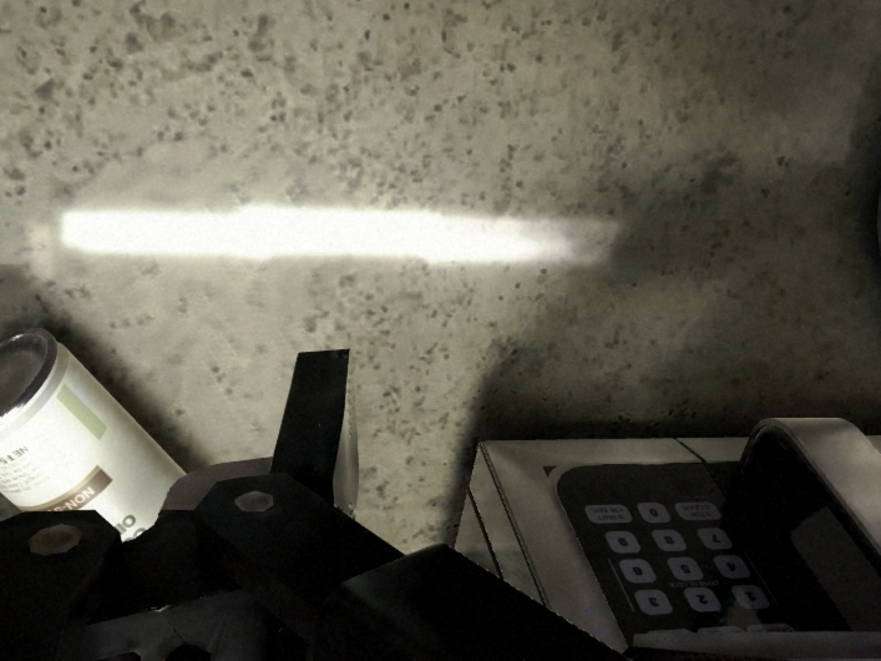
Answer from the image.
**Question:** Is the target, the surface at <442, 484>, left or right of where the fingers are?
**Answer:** That's left.

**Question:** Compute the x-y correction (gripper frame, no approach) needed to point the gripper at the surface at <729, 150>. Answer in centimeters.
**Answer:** You'd move 8.6 cm right and 3.8 cm down.

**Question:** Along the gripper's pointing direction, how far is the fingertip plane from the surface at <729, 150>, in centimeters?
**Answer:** 29.1 cm.

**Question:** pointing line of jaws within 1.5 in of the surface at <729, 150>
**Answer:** no

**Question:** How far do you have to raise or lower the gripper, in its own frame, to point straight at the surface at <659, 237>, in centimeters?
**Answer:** Go 7.5 cm down.

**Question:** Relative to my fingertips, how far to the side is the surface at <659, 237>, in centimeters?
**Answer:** I'd say 6.2 cm right.

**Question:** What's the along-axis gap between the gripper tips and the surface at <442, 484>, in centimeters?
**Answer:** Roughly 29.8 cm.

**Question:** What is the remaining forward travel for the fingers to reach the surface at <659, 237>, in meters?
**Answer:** 0.293 m ahead.

